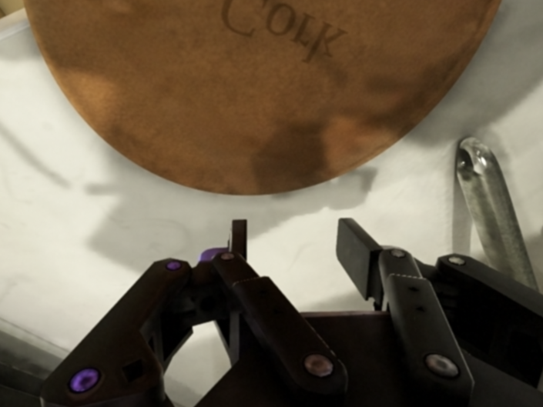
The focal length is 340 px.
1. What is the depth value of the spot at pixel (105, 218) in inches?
Approximately 7.5 inches.
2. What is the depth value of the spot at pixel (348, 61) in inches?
Approximately 5.6 inches.
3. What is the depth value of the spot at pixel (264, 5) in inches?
Approximately 4.7 inches.
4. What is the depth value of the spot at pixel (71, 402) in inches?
Approximately 2.6 inches.
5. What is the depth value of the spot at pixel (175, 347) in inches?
Approximately 4.4 inches.
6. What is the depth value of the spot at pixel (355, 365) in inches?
Approximately 3.3 inches.
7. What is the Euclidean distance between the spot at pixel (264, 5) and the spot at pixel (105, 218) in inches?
Approximately 5.7 inches.
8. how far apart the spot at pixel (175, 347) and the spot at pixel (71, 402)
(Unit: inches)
Approximately 1.8 inches.
